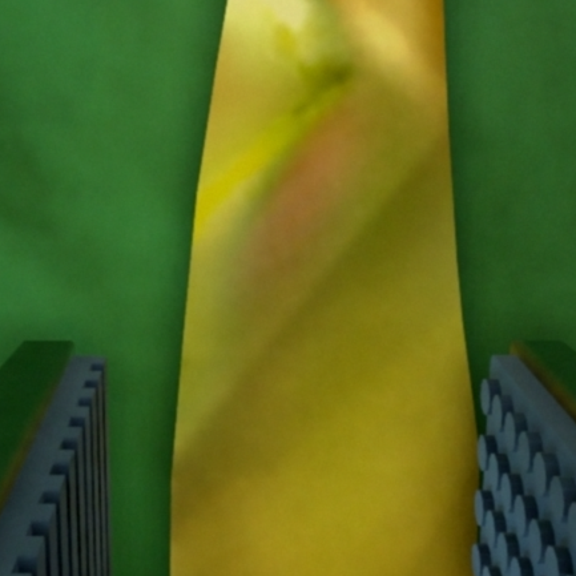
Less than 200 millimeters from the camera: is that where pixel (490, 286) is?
Yes.

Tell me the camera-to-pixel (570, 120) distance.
Around 133 millimeters.

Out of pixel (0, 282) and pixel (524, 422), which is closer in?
Pixel (524, 422).

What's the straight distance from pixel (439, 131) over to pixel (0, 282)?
Around 52 millimeters.

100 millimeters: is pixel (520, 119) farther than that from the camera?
Yes.

